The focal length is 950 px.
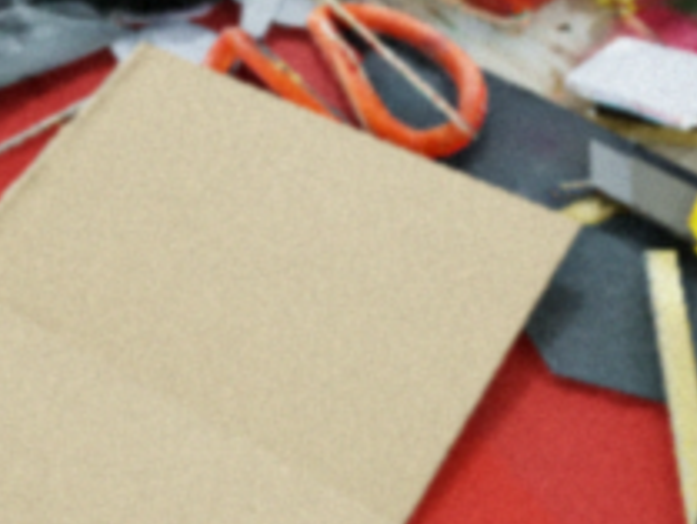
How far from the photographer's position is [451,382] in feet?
0.835

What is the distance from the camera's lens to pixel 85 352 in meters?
0.279

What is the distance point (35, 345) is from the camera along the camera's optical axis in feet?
0.923

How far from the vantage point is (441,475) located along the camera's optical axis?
24.8 centimetres

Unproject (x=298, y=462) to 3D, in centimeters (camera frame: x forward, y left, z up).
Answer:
(25.0, 1.2, -5.3)

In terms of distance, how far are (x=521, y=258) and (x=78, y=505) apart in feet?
0.448

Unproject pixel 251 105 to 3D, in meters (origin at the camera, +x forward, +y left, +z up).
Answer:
(0.317, 0.030, 0.050)

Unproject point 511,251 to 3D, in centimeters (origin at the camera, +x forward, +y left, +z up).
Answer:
(27.3, -4.8, 0.3)

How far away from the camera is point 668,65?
318 mm

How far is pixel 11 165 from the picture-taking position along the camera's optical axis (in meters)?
0.335

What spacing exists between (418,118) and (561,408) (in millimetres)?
122

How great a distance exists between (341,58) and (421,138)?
0.164ft

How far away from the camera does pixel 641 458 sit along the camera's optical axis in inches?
9.69

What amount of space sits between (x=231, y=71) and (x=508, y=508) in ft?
0.636

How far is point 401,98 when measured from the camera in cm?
34.0

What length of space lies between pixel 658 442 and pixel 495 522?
5.1cm

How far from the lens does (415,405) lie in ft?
0.829
